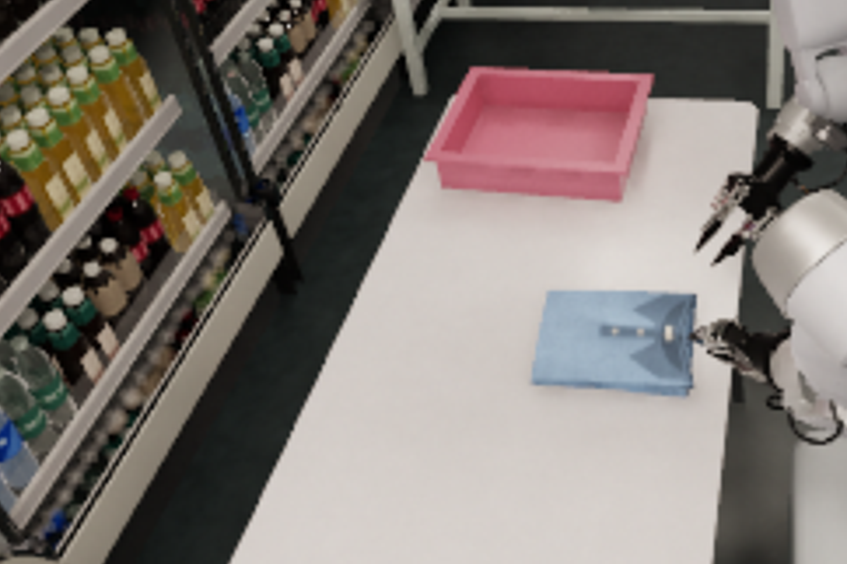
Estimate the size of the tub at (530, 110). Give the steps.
Physical size ≈ 35.7 cm
Opposite edges: (441, 123), (639, 139)
Size in pixels = √((639 − 441)² + (139 − 123)²) = 199 px
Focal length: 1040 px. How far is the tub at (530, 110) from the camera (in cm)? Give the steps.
Distance from the camera = focal length × physical size ÷ size in pixels = 1040 × 35.7 ÷ 199 = 186.6 cm
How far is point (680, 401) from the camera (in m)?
1.41
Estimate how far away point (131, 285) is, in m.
2.24
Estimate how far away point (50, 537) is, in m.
1.91
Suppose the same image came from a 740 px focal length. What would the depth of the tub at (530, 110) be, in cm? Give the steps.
Distance from the camera = focal length × physical size ÷ size in pixels = 740 × 35.7 ÷ 199 = 132.8 cm
